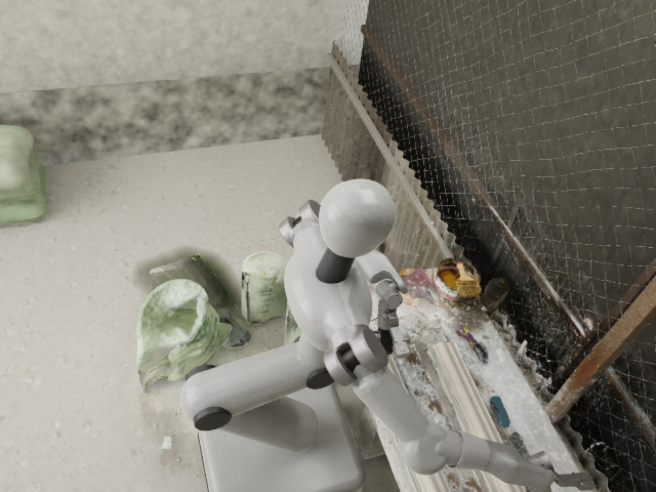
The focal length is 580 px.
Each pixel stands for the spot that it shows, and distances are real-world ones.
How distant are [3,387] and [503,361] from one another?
2.078 metres

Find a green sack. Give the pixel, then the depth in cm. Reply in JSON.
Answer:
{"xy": [179, 319], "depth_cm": 249.7}

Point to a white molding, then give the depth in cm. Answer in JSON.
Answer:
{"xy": [448, 365], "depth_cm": 196.5}

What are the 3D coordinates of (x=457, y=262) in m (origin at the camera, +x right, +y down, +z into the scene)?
(0.491, 0.064, 2.212)

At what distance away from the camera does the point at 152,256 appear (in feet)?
10.060

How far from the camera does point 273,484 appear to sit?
210.2 cm

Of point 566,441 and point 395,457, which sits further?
point 566,441

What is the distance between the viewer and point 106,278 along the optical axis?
2943 millimetres

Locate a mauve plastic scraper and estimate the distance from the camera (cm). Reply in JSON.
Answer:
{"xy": [419, 280], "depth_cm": 222.4}

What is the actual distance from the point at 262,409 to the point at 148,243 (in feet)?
5.115

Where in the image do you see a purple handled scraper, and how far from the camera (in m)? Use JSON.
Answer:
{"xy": [469, 337], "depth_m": 2.053}

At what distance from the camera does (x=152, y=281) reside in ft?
9.715

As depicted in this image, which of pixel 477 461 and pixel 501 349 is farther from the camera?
pixel 501 349

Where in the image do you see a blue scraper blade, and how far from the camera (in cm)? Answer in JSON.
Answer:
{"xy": [498, 403], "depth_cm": 191.6}

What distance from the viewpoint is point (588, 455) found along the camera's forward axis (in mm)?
1869

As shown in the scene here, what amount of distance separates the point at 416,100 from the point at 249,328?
1.387 m

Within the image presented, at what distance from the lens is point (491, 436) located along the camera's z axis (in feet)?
5.967

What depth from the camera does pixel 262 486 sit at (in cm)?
209.3

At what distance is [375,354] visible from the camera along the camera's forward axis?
1.345 metres

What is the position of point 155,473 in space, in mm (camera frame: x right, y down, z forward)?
(-699, 918, 2361)

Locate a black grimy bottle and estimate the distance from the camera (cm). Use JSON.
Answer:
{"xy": [490, 299], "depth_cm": 213.2}

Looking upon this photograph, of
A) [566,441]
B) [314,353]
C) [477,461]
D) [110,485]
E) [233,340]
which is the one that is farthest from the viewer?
[233,340]

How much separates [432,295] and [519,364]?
0.392 metres
